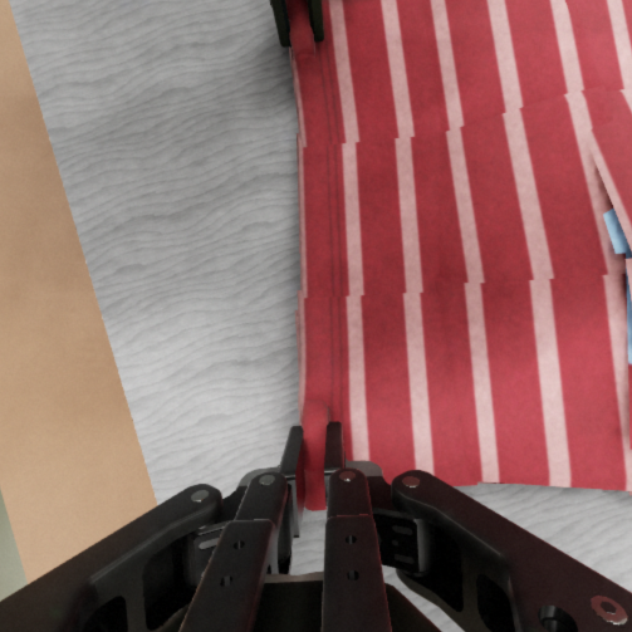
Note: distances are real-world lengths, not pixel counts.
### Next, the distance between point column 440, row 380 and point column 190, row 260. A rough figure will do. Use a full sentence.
The straight-line distance between point column 440, row 380 and point column 190, row 260 is 13 centimetres.

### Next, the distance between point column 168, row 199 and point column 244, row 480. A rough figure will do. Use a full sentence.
The straight-line distance between point column 168, row 199 and point column 244, row 480 is 13 centimetres.

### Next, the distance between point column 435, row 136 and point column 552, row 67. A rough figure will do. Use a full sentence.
The straight-line distance between point column 435, row 136 and point column 552, row 67 is 6 centimetres.

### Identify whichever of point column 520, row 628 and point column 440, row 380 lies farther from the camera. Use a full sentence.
Depth comparison of point column 520, row 628 and point column 440, row 380: the farther is point column 440, row 380.

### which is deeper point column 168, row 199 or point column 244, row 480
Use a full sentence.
Comparing how far point column 168, row 199 and point column 244, row 480 are from the camera, the farther is point column 168, row 199.

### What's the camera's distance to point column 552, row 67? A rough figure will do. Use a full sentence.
Relative to the camera, point column 552, row 67 sits at a depth of 15 centimetres.

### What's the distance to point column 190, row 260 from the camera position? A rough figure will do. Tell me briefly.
The camera depth at point column 190, row 260 is 18 centimetres.

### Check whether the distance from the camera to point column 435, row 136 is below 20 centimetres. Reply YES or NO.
YES

